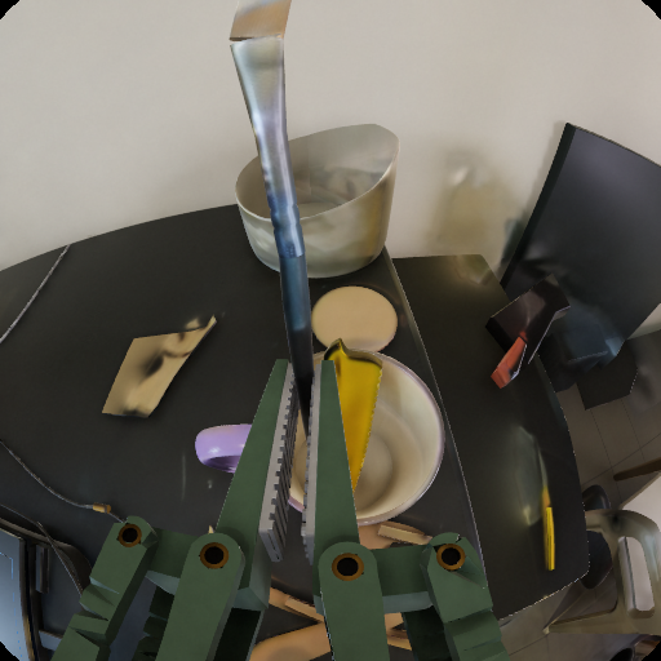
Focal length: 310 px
depth to the tan flat scrap at pixel (x=165, y=351) = 264mm
the paintbrush at pixel (x=260, y=67) depth estimate = 51mm
distance from camera to point (x=514, y=477) = 326mm
farther object (point (x=442, y=433) | point (x=461, y=611)) = point (x=442, y=433)
the paintbrush at pixel (x=260, y=67) ↔ the tan flat scrap at pixel (x=165, y=351) distance = 266mm
closer one (point (x=338, y=145), point (x=279, y=557)) = point (x=279, y=557)
depth at point (x=576, y=480) = 309mm
